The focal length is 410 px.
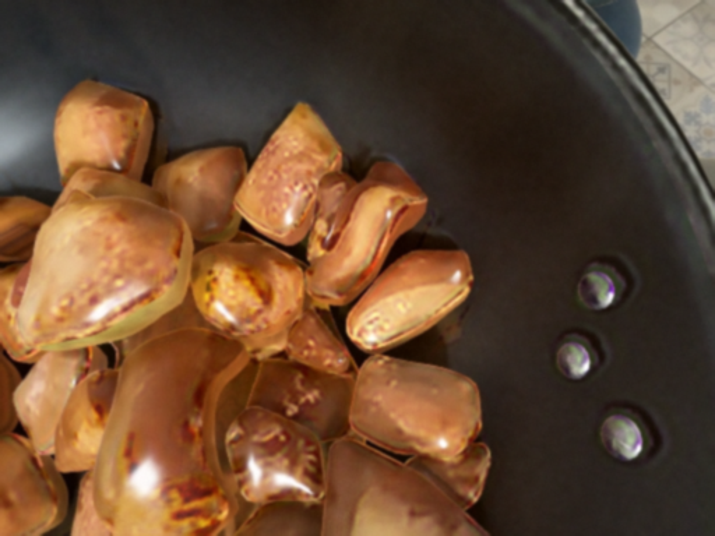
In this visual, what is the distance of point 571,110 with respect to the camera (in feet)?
0.36

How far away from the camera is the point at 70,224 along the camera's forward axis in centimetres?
10.8

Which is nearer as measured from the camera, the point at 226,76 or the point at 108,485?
the point at 108,485

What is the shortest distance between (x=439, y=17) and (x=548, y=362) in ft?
0.37

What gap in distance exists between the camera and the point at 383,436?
0.395 feet

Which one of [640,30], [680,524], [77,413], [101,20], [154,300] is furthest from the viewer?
[640,30]

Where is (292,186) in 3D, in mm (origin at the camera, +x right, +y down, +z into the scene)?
(-25, -31, 157)

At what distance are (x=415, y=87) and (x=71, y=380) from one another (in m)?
0.16

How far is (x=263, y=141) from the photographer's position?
0.19 meters

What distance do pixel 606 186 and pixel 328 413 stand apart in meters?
0.11

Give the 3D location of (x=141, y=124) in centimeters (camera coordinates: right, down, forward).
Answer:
(-9.3, -6.2, 17.6)

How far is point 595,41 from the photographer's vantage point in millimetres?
101

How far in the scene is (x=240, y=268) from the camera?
0.14 m

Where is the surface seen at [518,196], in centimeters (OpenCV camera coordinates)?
(5.2, -2.3, 13.2)

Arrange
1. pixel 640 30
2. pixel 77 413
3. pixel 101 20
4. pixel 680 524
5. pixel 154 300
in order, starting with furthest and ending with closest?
pixel 640 30
pixel 101 20
pixel 77 413
pixel 154 300
pixel 680 524

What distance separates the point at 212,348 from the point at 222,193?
72 mm

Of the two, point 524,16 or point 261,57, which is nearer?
point 524,16

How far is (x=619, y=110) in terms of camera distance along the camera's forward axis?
10.0cm

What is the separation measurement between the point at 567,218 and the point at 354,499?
0.322 ft

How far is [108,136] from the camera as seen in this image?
0.551ft

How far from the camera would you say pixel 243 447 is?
0.12 meters

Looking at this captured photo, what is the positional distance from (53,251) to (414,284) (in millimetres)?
103
